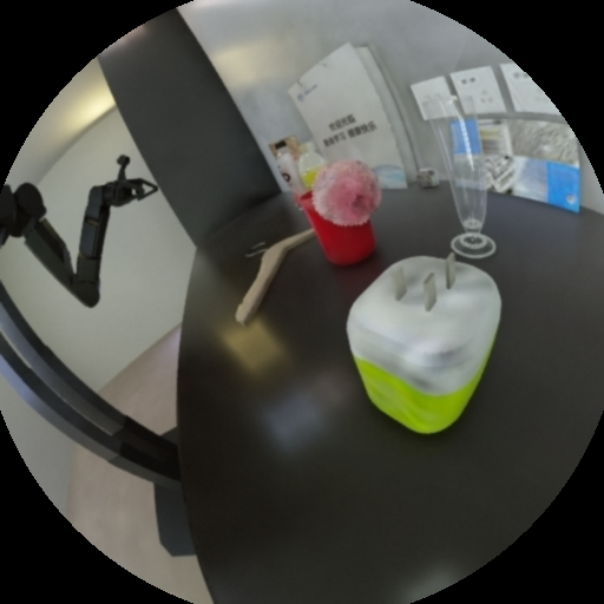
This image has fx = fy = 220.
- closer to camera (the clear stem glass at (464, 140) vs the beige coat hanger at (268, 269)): the clear stem glass
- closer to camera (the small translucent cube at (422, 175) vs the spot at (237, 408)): the spot at (237, 408)
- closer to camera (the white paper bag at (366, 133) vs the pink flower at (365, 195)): the pink flower
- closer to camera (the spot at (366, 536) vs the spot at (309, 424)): the spot at (366, 536)
